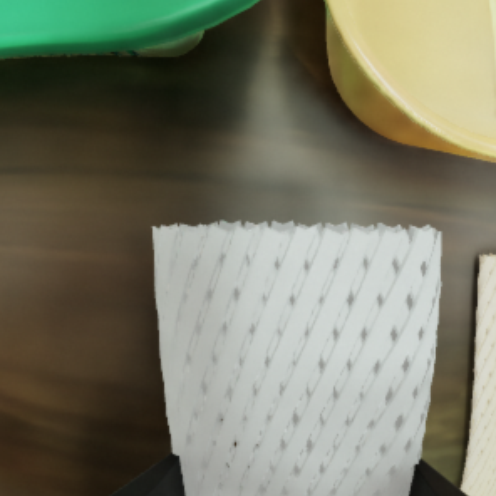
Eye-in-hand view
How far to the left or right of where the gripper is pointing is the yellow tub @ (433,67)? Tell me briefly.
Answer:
Something like 0.056m to the right.
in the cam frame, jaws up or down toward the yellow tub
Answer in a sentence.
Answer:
That's a move up.
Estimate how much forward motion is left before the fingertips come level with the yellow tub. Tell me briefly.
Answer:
0.103m or so.
